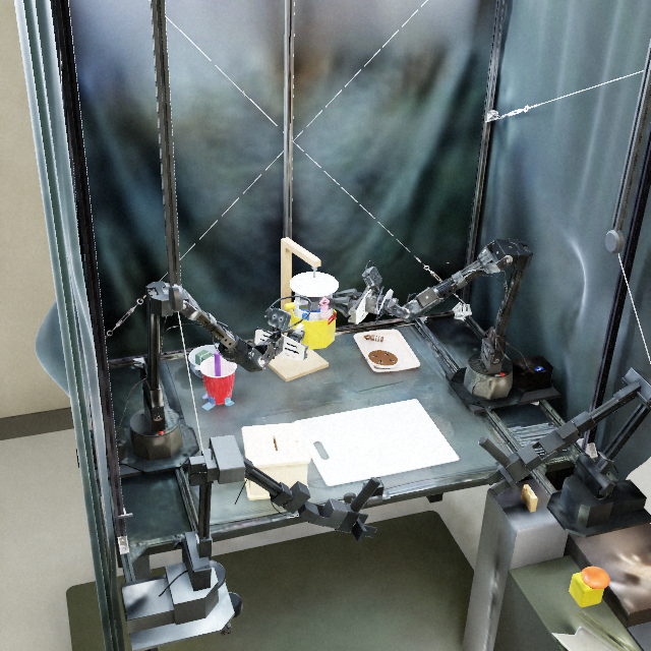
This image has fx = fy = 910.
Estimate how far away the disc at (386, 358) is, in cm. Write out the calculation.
Real size ≈ 10.4 cm
Edges: (366, 358), (399, 358)
Size in pixels = 399 − 366 = 33 px
Distance = focal length × real size ÷ size in pixels = 910 × 10.4 ÷ 33 = 286.8 cm
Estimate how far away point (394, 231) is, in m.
2.756
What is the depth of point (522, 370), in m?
2.574
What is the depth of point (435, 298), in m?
2.364
